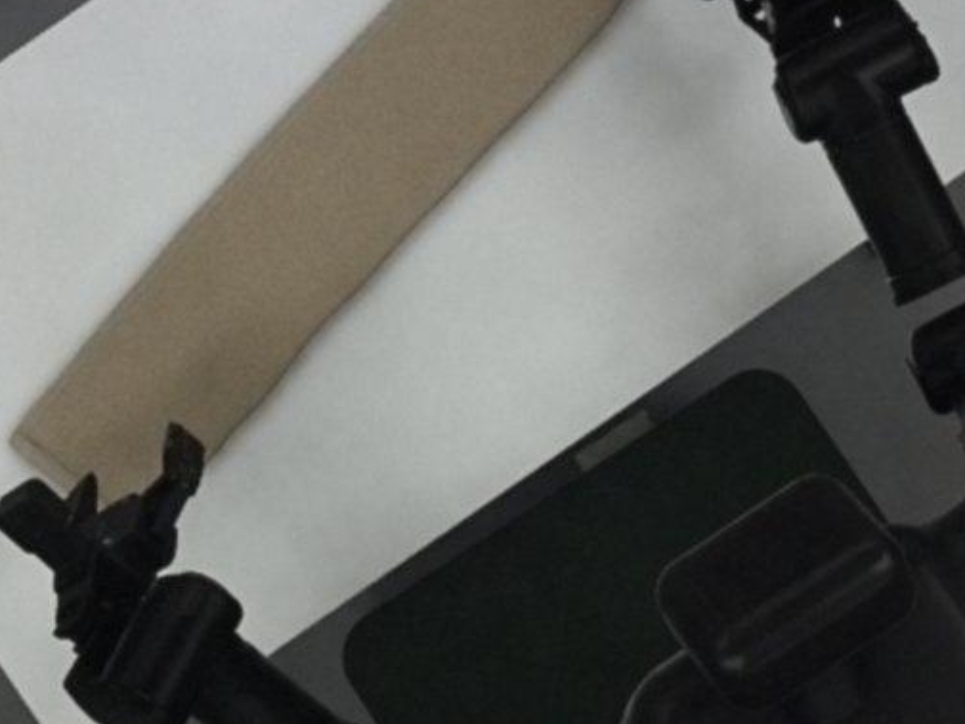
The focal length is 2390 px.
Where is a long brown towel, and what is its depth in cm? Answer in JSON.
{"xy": [293, 201], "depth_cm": 224.3}
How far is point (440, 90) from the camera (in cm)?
224.6
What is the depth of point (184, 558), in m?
2.231
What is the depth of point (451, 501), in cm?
223.0
